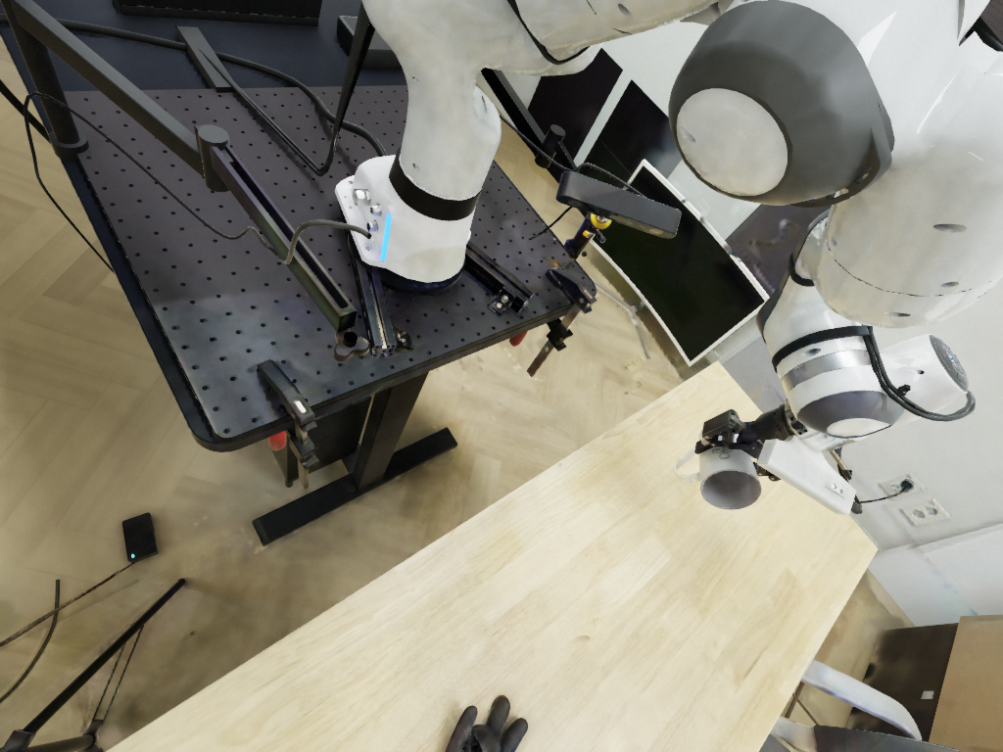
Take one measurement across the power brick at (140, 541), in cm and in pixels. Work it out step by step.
Actual size ~ 9.9 cm
Edges: (136, 517), (144, 559)
Size in pixels = sqrt((144 - 136)**2 + (559 - 517)**2) = 43 px
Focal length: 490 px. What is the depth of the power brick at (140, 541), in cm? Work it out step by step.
Distance from the camera = focal length * actual size / size in pixels = 490 * 9.9 / 43 = 112.8 cm
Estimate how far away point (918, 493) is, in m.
1.779
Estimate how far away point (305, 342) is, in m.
0.634
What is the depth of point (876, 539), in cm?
195.5
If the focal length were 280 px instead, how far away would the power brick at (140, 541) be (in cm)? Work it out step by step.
Distance from the camera = focal length * actual size / size in pixels = 280 * 9.9 / 43 = 64.5 cm
